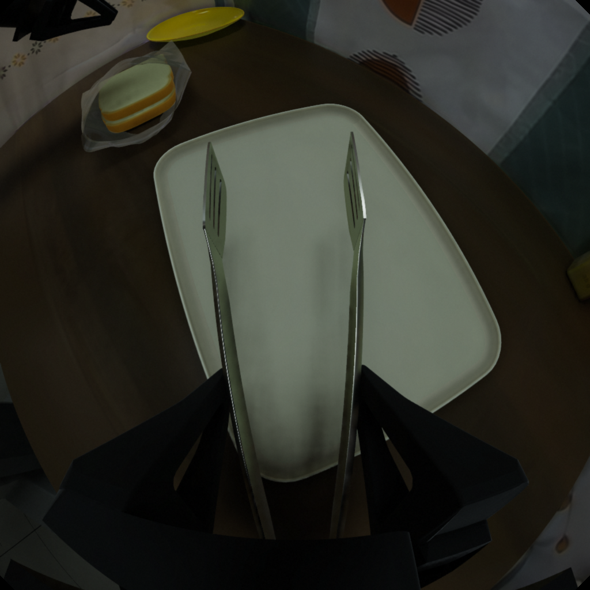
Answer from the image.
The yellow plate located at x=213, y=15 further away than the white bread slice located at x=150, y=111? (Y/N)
Y.
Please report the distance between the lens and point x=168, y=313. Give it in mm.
199
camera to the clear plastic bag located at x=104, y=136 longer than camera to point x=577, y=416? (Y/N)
Y.
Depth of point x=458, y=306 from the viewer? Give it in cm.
20.3
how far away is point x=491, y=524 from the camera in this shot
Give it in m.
0.147
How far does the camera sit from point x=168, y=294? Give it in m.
0.203
